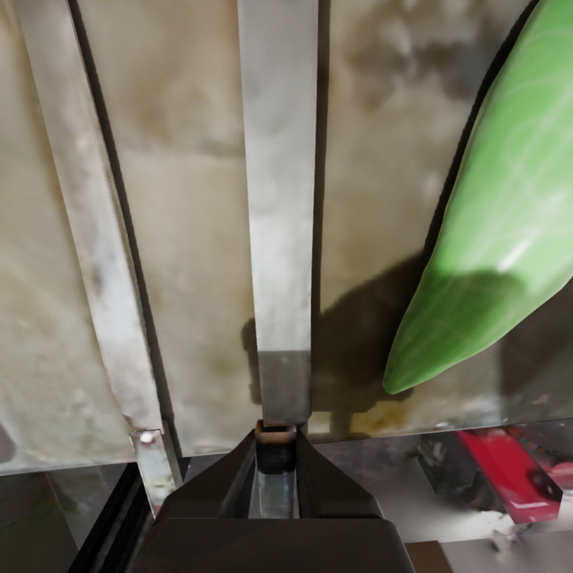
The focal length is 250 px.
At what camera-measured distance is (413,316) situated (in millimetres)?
124

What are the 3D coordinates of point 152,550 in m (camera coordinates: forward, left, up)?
(0.062, 0.035, -0.068)

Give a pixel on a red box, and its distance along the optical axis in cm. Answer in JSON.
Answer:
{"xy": [495, 452], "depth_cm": 116.6}

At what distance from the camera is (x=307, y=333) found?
11.8cm

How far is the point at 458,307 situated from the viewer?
0.102m

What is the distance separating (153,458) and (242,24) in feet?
0.762

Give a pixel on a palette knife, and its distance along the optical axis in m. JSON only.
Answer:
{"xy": [276, 90], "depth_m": 0.085}

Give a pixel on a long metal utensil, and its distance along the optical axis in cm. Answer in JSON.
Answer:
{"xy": [84, 128], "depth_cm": 10.6}

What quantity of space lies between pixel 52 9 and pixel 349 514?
202mm

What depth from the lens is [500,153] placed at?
0.089 metres

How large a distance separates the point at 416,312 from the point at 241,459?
0.344 ft

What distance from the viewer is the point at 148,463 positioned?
16.6 cm

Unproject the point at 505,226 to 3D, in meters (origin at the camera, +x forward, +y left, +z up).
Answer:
(0.088, -0.077, 0.021)

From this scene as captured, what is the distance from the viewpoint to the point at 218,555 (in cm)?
6.2

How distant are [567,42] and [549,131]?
0.025 m

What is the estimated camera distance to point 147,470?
16.9 cm

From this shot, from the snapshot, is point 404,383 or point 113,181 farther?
point 404,383

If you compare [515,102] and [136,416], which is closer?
[515,102]

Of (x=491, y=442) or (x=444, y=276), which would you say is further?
(x=491, y=442)

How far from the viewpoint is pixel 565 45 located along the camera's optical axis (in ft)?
0.251
